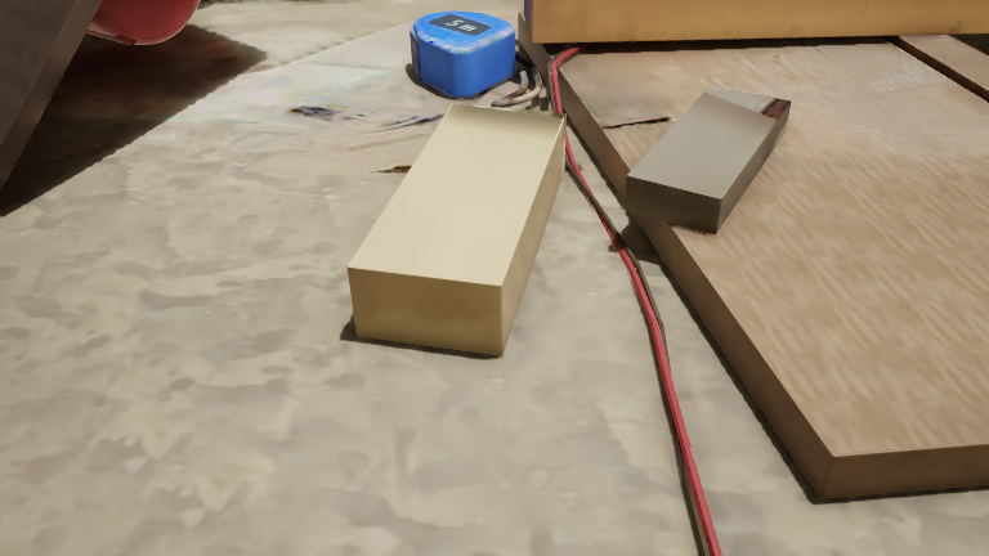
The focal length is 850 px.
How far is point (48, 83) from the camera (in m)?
0.404
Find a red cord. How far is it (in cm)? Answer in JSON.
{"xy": [656, 326], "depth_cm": 33.0}
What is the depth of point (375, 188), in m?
0.433
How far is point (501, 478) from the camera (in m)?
0.276
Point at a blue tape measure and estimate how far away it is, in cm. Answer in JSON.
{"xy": [456, 62], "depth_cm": 50.6}
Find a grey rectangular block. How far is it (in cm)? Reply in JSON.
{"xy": [716, 153], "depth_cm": 37.5}
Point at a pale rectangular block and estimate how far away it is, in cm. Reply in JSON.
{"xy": [488, 174], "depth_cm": 37.2}
